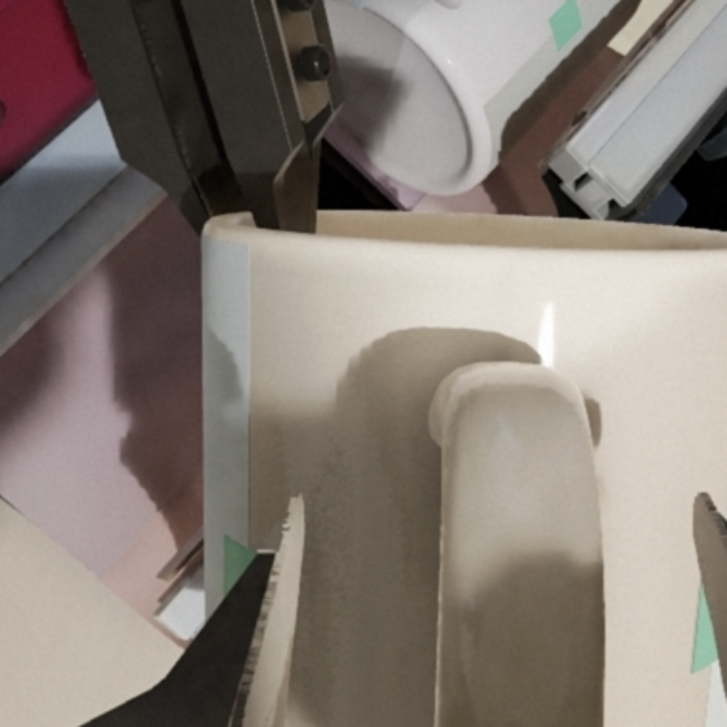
<question>Could you figure out which of the spot at x=172, y=411 and the spot at x=212, y=229 is farther away? Return JSON.</question>
<answer>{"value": "spot at x=172, y=411"}</answer>
<question>How much greater is the camera distance to the spot at x=692, y=235 than to the spot at x=579, y=519 (cm)? Return JSON.</question>
<answer>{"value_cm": 8.3}</answer>
<question>Who's farther from the camera here, the spot at x=62, y=10 or the spot at x=392, y=394? Return JSON.</question>
<answer>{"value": "spot at x=62, y=10"}</answer>
<question>Tell me the distance from the viewpoint to the spot at x=243, y=400. Answer in cm. Return JSON.</question>
<answer>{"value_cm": 13.8}</answer>
<question>In the actual world, the spot at x=62, y=10 is how far from the spot at x=212, y=229 (cm)? Return JSON.</question>
<answer>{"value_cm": 14.7}</answer>
<question>Give the 3D distance separating the spot at x=243, y=400 and the spot at x=172, y=411. Answer in cm. Return JSON.</question>
<answer>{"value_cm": 21.7}</answer>
